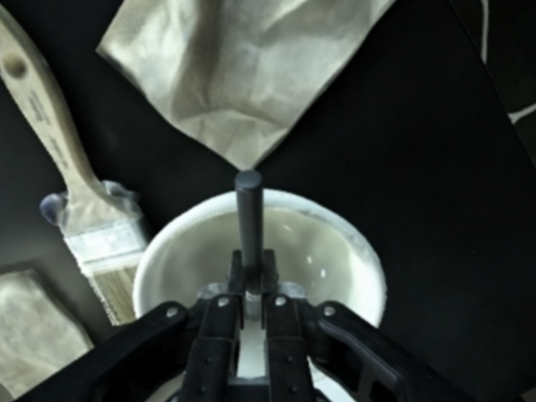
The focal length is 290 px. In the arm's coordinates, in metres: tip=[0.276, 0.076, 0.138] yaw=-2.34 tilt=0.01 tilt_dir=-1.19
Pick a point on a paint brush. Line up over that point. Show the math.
Paint brush: pixel (108, 230)
Going straight down, the gripper lands at: (255, 229)
Gap right in the picture: about -0.097 m
Gap up in the picture: about 0.002 m
Picture right, in the arm's axes = (cos(yaw), sin(yaw)) = (cos(-2.34), sin(-2.34)) = (-0.696, -0.718)
Picture up, in the arm's axes = (-sin(yaw), cos(yaw)) = (0.718, -0.696)
Move = gap right * picture right + gap up * picture up = -0.097 * (-0.696, -0.718) + 0.002 * (0.718, -0.696) = (0.069, 0.068) m
Goal = tip + move = (0.276, 0.076) + (0.069, 0.068) = (0.345, 0.144) m
Distance to move = sqrt(0.069^2 + 0.068^2) = 0.097 m
Already lined up (within 0.02 m)? 0.097 >= 0.02, so no
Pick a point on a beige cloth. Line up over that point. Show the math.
Beige cloth: pixel (19, 349)
Going straight down, the gripper lands at: (255, 229)
Gap right in the picture: about -0.203 m
Gap up in the picture: about -0.117 m
Picture right, in the arm's axes = (cos(yaw), sin(yaw)) = (cos(-2.34), sin(-2.34)) = (-0.696, -0.718)
Picture up, in the arm's axes = (-sin(yaw), cos(yaw)) = (0.718, -0.696)
Move = gap right * picture right + gap up * picture up = -0.203 * (-0.696, -0.718) + (-0.117) * (0.718, -0.696) = (0.057, 0.227) m
Goal = tip + move = (0.276, 0.076) + (0.057, 0.227) = (0.333, 0.303) m
Distance to move = sqrt(0.057^2 + 0.227^2) = 0.234 m
Already lined up (within 0.02 m)? 0.234 >= 0.02, so no
